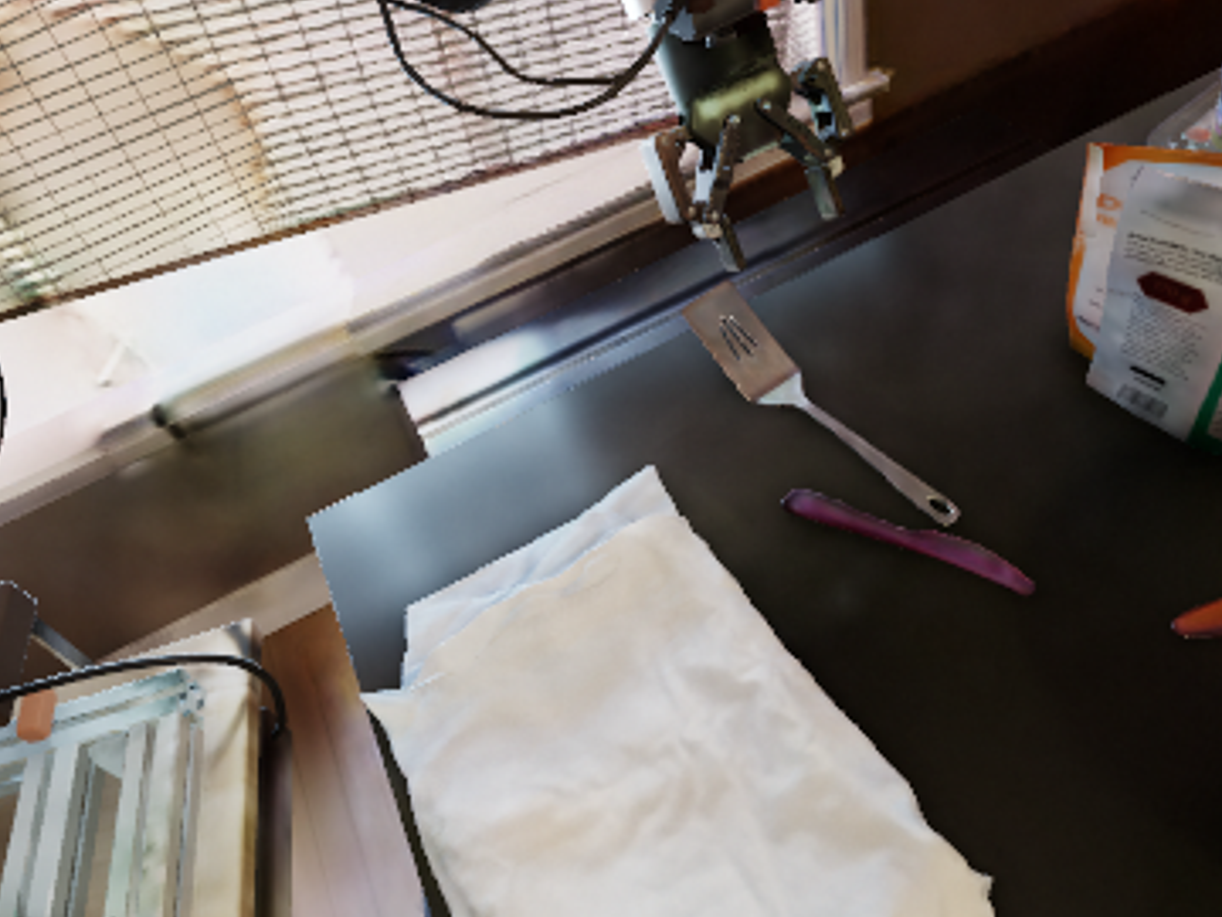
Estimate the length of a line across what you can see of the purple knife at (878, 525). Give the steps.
Actual span ~ 17.1 cm
Endpoints: (788, 494), (1028, 579)
Span in pixels = sqrt((1028 - 788)**2 + (579 - 494)**2) = 255 px
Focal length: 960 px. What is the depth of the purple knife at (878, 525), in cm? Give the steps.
Depth = focal length * actual span / span in pixels = 960 * 17.1 / 255 = 64.4 cm
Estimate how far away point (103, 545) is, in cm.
142.3
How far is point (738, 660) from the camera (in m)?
0.612
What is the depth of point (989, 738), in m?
0.576
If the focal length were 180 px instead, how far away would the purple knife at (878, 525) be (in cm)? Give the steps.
Depth = focal length * actual span / span in pixels = 180 * 17.1 / 255 = 12.1 cm
